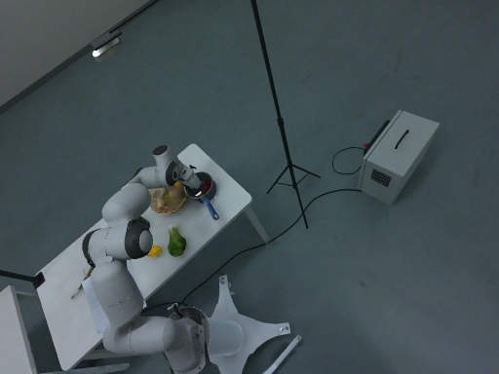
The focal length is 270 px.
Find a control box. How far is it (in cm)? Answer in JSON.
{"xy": [382, 177], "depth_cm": 174.6}
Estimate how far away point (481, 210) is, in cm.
182.3
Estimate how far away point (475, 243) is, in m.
1.744
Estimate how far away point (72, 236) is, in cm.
259.6
